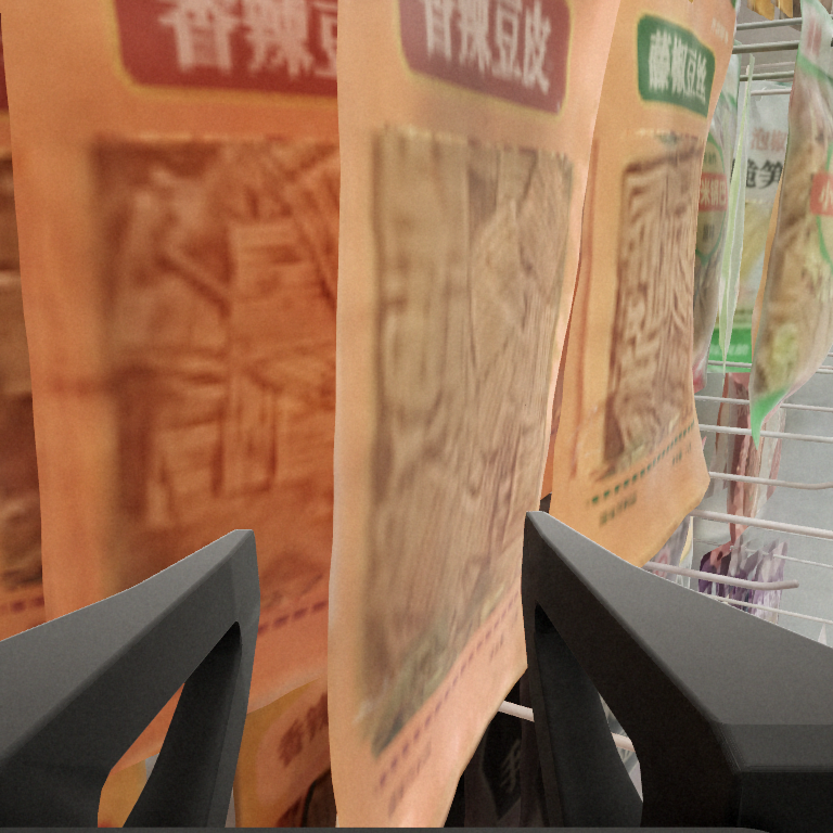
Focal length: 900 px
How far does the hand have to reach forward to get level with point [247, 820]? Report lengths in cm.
15.0 centimetres
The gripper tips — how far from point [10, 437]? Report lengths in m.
0.167 metres
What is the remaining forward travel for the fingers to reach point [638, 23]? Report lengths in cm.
23.8 centimetres
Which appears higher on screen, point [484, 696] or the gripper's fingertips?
the gripper's fingertips
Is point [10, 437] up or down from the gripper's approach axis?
down
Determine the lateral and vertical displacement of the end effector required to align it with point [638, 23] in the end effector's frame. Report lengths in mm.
right: 83 millimetres, then up: 63 millimetres
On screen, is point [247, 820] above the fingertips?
no
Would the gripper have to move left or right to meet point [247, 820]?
left
